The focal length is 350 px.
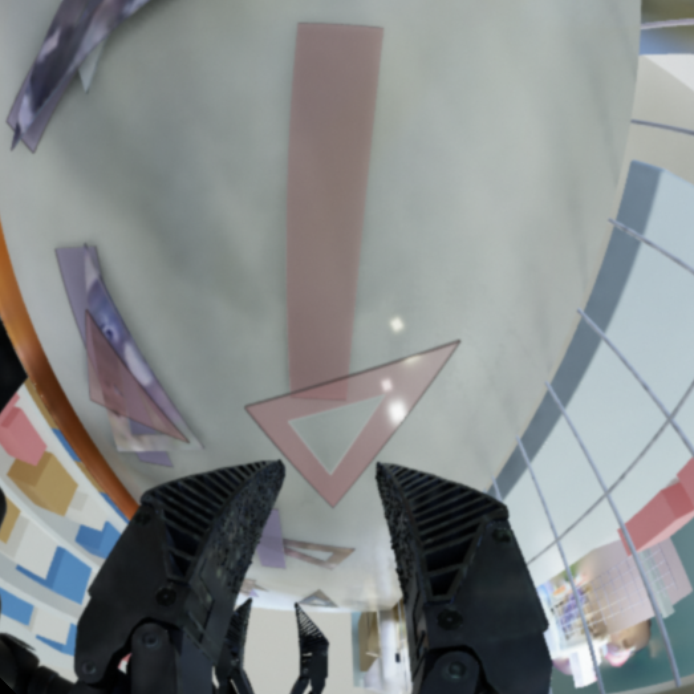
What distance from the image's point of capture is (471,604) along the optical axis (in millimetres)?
52

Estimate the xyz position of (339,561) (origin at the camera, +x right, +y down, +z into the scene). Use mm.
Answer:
(-11, 230, 322)

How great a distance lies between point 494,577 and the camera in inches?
2.23

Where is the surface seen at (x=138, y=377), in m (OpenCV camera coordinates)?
(-0.110, 0.017, 0.160)

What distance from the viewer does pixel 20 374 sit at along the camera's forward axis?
511 mm

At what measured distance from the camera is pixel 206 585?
2.39 inches

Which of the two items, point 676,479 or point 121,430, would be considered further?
point 676,479

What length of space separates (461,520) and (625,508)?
18.28 inches

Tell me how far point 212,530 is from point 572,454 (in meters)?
0.26

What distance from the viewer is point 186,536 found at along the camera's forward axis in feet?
0.23

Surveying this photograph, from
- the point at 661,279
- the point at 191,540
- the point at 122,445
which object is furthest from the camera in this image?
the point at 122,445

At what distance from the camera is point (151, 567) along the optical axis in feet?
0.19

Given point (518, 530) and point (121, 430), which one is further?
point (518, 530)

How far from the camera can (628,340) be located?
0.15 meters

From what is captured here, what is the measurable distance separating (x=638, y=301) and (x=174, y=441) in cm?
28.1

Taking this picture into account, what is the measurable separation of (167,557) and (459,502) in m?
0.07

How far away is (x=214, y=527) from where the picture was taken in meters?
0.07
